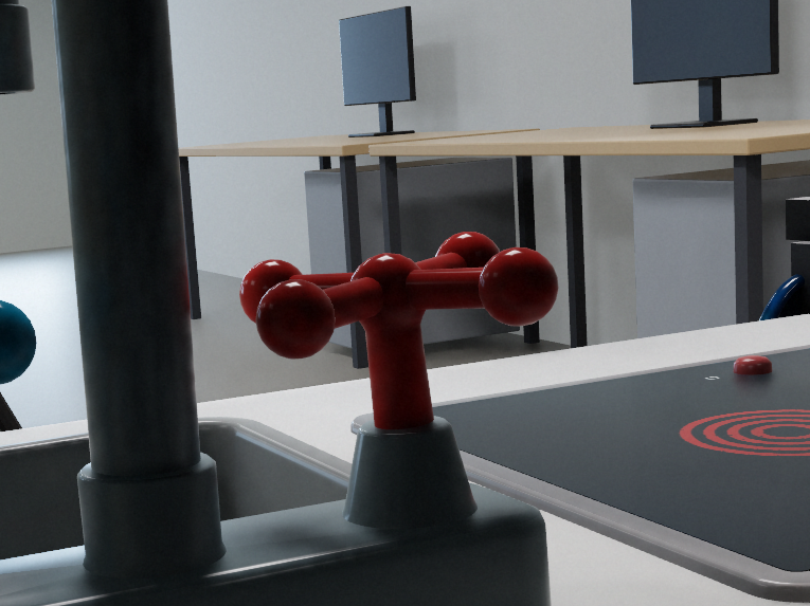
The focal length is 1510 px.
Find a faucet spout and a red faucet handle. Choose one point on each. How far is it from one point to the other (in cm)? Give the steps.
Faucet spout: at (148, 391), depth ≈ 22.2 cm
Red faucet handle: at (398, 374), depth ≈ 24.1 cm
Gap in the image plane ≈ 3.9 cm
Depth gap = 24.1 - 22.2 = 1.9 cm
Total distance = sqrt(gap in the image plane^2 + depth gap^2) = sqrt(3.9^2 + 1.9^2) = 4.3 cm
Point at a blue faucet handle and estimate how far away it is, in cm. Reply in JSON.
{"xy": [3, 342], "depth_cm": 20.4}
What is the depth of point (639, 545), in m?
0.287
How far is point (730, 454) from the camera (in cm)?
34.1
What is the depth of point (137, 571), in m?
0.225
